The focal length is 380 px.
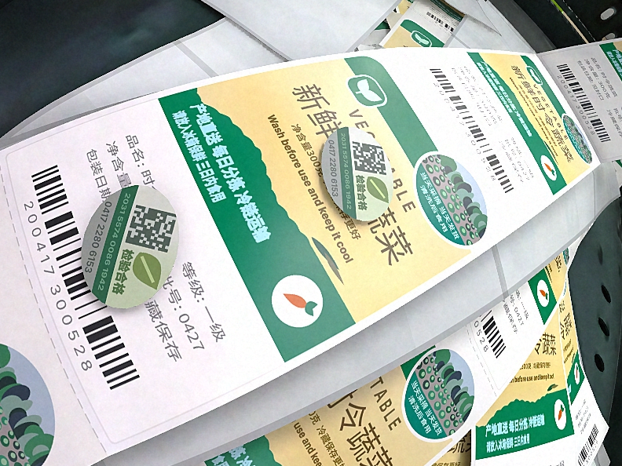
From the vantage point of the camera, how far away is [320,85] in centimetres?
8.9

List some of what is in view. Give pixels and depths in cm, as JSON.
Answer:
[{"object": "green sticker", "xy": [129, 259], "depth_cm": 6.1}]

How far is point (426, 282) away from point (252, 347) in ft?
0.14

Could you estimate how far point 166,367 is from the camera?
59 millimetres

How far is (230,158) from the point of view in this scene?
7.5 centimetres

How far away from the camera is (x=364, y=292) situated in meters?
0.08

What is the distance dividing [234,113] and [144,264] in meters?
0.04

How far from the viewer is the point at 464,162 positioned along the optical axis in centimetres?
9.9

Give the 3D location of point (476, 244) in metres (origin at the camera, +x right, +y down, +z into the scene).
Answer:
(0.043, 0.003, 0.092)

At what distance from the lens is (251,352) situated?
65 millimetres

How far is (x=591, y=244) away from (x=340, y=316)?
0.22 meters

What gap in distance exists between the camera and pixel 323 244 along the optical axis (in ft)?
0.25

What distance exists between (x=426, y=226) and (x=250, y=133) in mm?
45

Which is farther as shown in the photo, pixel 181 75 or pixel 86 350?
pixel 181 75

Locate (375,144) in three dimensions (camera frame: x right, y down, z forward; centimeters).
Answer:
(1.5, -2.1, 8.7)

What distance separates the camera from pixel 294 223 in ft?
0.25

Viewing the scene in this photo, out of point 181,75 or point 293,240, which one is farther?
point 181,75

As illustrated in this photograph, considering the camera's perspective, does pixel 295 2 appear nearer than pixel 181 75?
No
